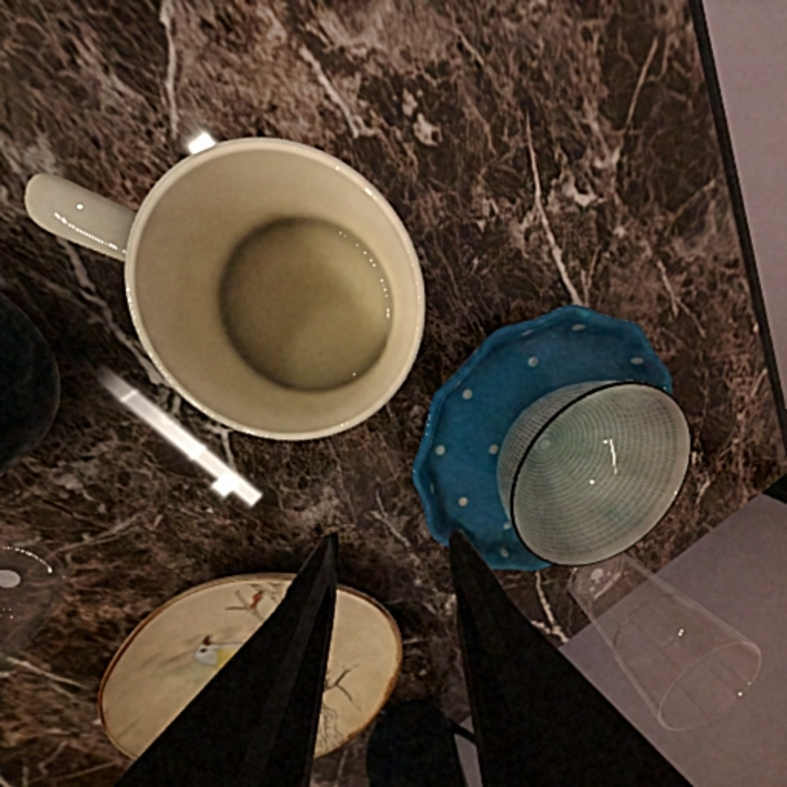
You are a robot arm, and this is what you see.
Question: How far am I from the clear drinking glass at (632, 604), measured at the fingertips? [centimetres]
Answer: 25.2 cm

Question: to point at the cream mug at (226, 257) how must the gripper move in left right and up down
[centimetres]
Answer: 8.2 cm to the left, 9.2 cm up

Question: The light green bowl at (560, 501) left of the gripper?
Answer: No

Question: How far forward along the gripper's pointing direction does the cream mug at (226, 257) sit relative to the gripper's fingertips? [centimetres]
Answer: 9.5 cm

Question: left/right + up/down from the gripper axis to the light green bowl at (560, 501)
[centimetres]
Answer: 11.8 cm to the right, 6.2 cm down

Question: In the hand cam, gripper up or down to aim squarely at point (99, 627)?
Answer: Down

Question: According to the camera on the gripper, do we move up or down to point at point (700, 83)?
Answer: Up

